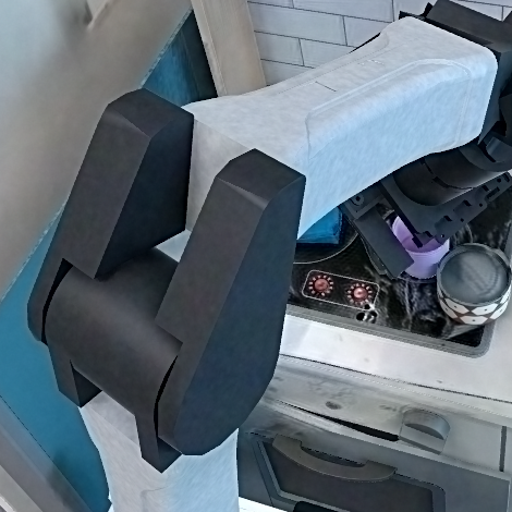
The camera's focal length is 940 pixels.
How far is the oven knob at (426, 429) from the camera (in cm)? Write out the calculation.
Real size ≈ 4.0 cm
Edges: (402, 421), (446, 437)
Apparent size = √((446 − 402)² + (437 − 421)²) = 47 px
Depth = focal length × real size ÷ apparent size = 940 × 4.0 ÷ 47 = 80.0 cm
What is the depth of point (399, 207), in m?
0.67
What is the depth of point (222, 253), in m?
0.35
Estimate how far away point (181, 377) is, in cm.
35.7
